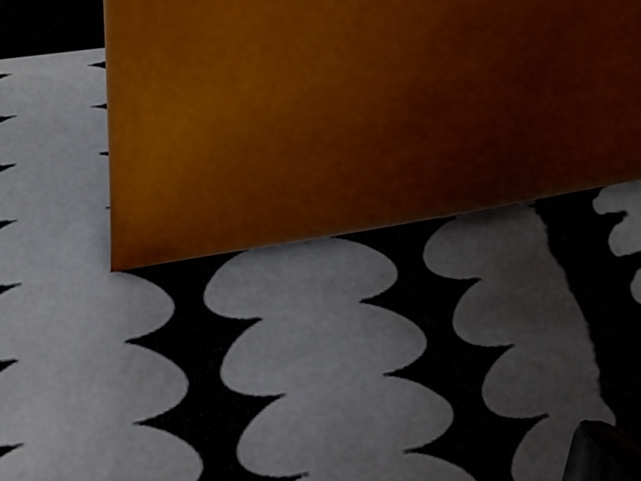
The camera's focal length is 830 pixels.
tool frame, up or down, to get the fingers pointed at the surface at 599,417 down
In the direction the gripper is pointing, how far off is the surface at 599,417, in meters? 0.098 meters
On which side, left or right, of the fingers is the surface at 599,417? right
